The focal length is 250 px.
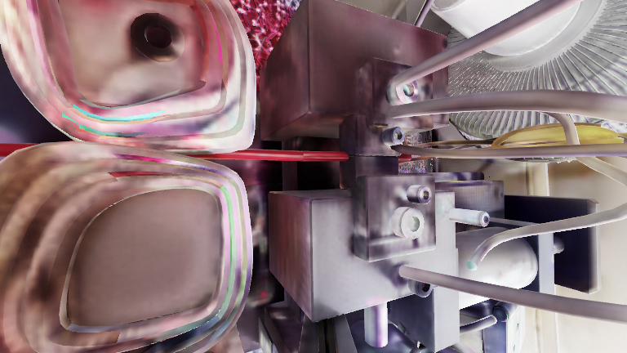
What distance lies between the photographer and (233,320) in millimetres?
73

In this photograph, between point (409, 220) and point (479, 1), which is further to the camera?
point (479, 1)

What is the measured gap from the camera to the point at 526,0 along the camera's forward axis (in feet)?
0.813

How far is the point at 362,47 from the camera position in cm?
9.5

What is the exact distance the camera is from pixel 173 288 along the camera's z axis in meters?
0.069

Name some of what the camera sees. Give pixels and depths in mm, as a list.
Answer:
- single red wire [341,155]: 91 mm

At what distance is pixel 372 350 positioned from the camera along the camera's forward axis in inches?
3.90

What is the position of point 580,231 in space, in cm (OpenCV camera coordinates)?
(23.5, 4.8, 22.2)

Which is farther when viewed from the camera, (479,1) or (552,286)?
(479,1)

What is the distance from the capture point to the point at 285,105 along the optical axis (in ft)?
0.353

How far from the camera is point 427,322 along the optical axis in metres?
0.135

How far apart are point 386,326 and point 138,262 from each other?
0.092 meters

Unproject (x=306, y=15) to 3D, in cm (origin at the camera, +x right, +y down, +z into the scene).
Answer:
(-0.2, -5.5, 8.6)

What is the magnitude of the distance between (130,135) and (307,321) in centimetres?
7.7

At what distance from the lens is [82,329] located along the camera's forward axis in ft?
0.195

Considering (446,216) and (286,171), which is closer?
(446,216)

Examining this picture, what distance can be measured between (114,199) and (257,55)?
212 mm

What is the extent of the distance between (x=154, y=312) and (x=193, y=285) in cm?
1.1
